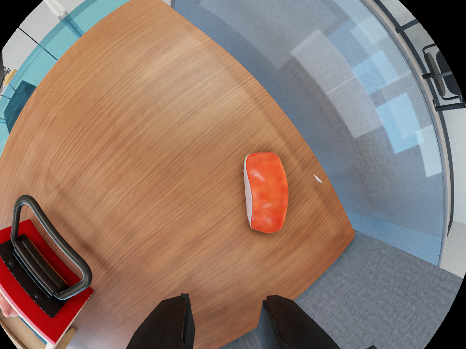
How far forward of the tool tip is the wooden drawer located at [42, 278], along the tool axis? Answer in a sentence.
The approach-axis offset between the TCP and the wooden drawer located at [42, 278] is 1.9 cm.

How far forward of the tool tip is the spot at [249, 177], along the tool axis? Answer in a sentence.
The approach-axis offset between the TCP and the spot at [249, 177] is 5.9 cm.

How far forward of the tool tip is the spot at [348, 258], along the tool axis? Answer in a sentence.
The approach-axis offset between the TCP and the spot at [348, 258] is 9.0 cm.

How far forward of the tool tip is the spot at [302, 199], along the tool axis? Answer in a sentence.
The approach-axis offset between the TCP and the spot at [302, 199] is 8.9 cm.

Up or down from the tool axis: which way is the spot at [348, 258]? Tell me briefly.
The gripper should go down.

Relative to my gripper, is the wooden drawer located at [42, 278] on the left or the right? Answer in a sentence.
Relative to the gripper, the wooden drawer located at [42, 278] is on the left.

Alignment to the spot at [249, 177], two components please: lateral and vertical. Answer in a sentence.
You point straight at the spot at [249, 177] after moving 1.7 cm right and 5.9 cm up.

